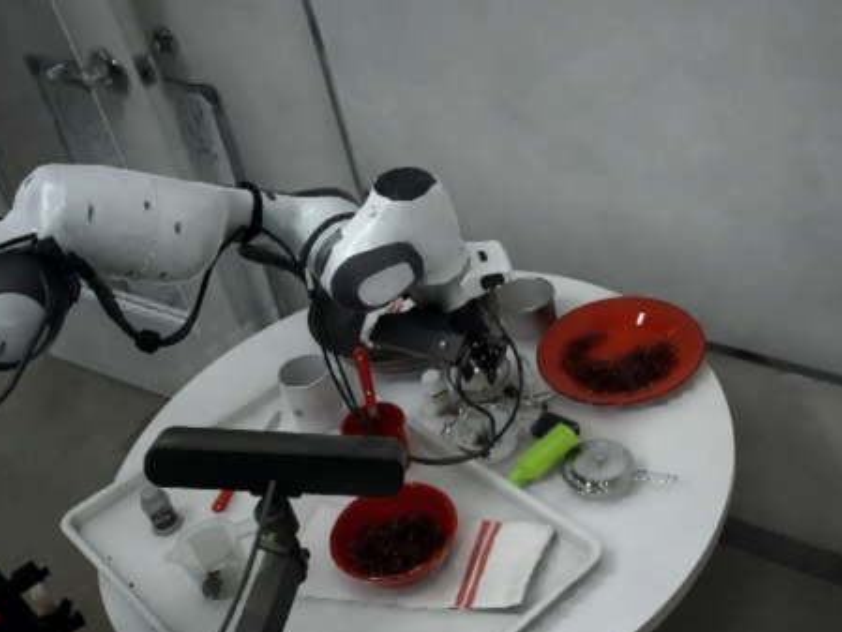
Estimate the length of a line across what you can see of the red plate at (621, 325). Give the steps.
True span: about 25.9 cm
Edge pixels: (536, 351), (704, 351)
Span in pixels = 704 - 536 = 168 px
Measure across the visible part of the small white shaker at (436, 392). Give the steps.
True span: about 7.7 cm
Edge pixels: (432, 369), (442, 417)
Span in pixels = sqrt((442 - 432)^2 + (417 - 369)^2) = 49 px
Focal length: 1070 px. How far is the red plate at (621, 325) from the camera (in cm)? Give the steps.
Distance from the camera = focal length * true span / span in pixels = 1070 * 25.9 / 168 = 165.0 cm
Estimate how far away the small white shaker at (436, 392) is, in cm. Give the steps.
Distance from the camera = focal length * true span / span in pixels = 1070 * 7.7 / 49 = 168.1 cm
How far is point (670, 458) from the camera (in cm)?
147.7
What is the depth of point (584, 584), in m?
1.330
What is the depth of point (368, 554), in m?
1.382
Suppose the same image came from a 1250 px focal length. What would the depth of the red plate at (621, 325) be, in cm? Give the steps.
Distance from the camera = focal length * true span / span in pixels = 1250 * 25.9 / 168 = 192.7 cm
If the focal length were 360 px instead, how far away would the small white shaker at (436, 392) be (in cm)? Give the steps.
Distance from the camera = focal length * true span / span in pixels = 360 * 7.7 / 49 = 56.6 cm
